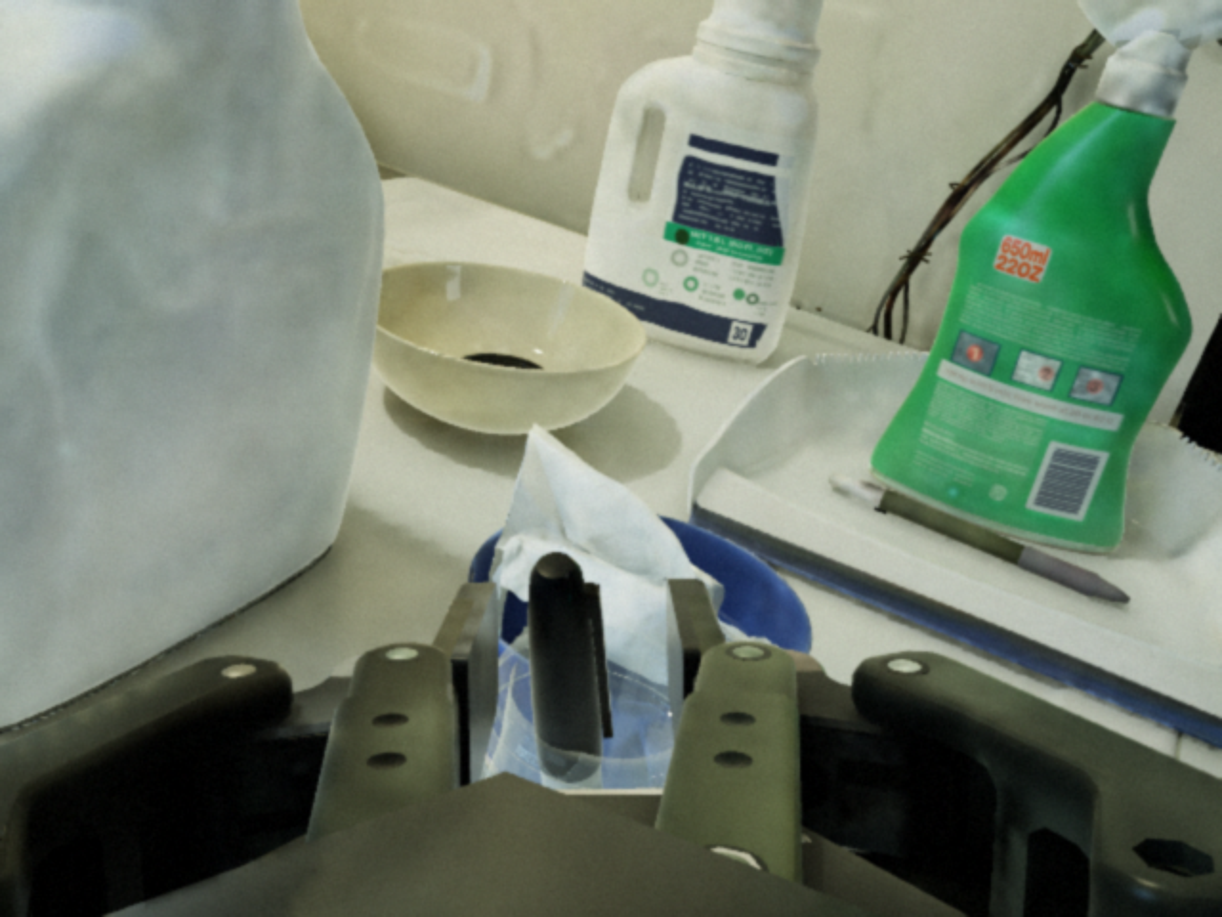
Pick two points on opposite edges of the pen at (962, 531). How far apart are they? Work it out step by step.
Physical span ≈ 14.2 cm
Endpoints: (829, 477), (1130, 600)
Span in pixels = √((1130 − 829)² + (600 − 477)²) = 325 px
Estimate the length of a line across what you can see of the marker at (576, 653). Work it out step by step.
Physical span ≈ 1.3 cm
Endpoints: (529, 658), (604, 651)
Span in pixels = √((604 − 529)² + (658 − 651)²) = 75 px
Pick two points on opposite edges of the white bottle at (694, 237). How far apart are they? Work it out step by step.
Physical span ≈ 16.2 cm
Endpoints: (672, 347), (729, 74)
Span in pixels = √((729 − 672)² + (347 − 74)²) = 279 px
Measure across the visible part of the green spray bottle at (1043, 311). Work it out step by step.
Physical span ≈ 10.4 cm
Endpoints: (952, 280), (1179, 358)
Span in pixels = √((1179 − 952)² + (358 − 280)²) = 240 px
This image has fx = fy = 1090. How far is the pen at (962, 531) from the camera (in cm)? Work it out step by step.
Depth = focal length × physical span / span in pixels = 1090 × 14.2 / 325 = 47.6 cm
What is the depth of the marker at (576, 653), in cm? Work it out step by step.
Depth = focal length × physical span / span in pixels = 1090 × 1.3 / 75 = 18.9 cm
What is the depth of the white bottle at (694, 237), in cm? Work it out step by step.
Depth = focal length × physical span / span in pixels = 1090 × 16.2 / 279 = 63.3 cm
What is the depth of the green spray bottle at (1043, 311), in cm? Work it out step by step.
Depth = focal length × physical span / span in pixels = 1090 × 10.4 / 240 = 47.2 cm
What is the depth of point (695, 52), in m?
0.627
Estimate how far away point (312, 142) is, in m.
0.305
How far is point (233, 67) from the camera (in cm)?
26.5
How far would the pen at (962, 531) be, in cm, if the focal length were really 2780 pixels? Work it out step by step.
Depth = focal length × physical span / span in pixels = 2780 × 14.2 / 325 = 121.5 cm
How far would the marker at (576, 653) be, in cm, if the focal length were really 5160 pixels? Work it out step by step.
Depth = focal length × physical span / span in pixels = 5160 × 1.3 / 75 = 89.4 cm
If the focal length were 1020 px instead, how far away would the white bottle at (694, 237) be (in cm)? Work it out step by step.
Depth = focal length × physical span / span in pixels = 1020 × 16.2 / 279 = 59.2 cm
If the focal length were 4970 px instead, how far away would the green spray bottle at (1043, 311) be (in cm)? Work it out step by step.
Depth = focal length × physical span / span in pixels = 4970 × 10.4 / 240 = 215.4 cm
